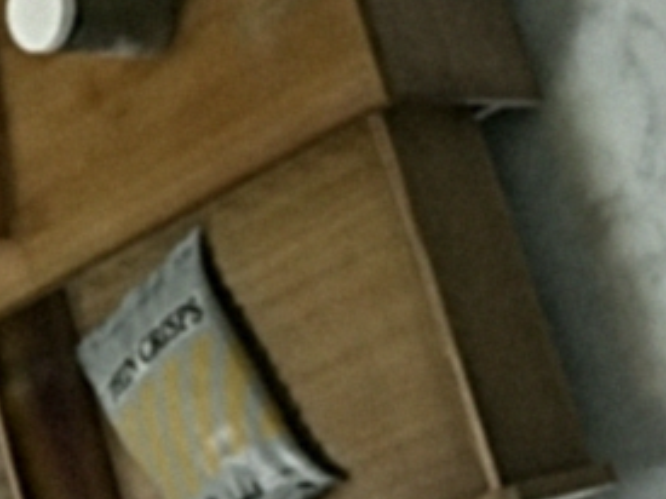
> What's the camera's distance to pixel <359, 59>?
~0.911 m
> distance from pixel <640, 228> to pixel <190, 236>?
~0.290 m
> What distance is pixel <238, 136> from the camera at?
~0.966 m
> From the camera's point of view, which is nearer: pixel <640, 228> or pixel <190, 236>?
pixel <640, 228>
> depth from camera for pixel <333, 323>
~1.059 m
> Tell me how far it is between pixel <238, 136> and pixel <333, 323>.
~0.145 m
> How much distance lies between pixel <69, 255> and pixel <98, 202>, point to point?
~0.039 m
